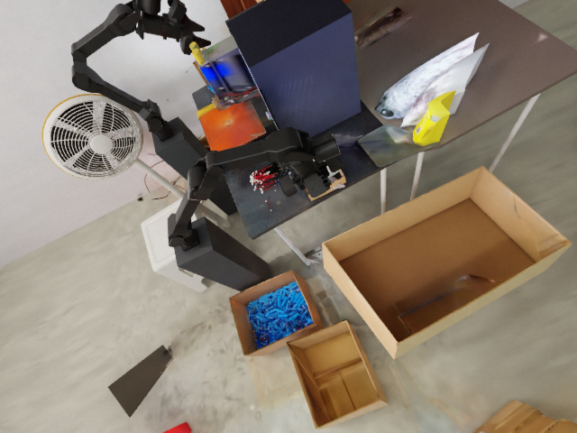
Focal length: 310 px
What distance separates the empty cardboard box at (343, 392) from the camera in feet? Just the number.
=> 4.5
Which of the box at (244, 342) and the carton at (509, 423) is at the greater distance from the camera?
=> box
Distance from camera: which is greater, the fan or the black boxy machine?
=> fan
